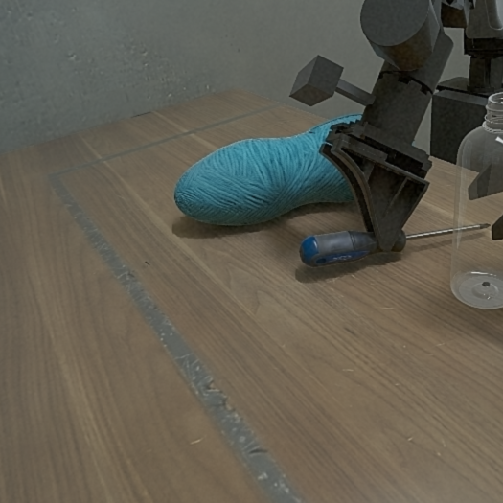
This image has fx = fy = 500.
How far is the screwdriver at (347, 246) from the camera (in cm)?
52.6
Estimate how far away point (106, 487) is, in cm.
35.5
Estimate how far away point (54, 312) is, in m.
0.538
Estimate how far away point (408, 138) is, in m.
0.484
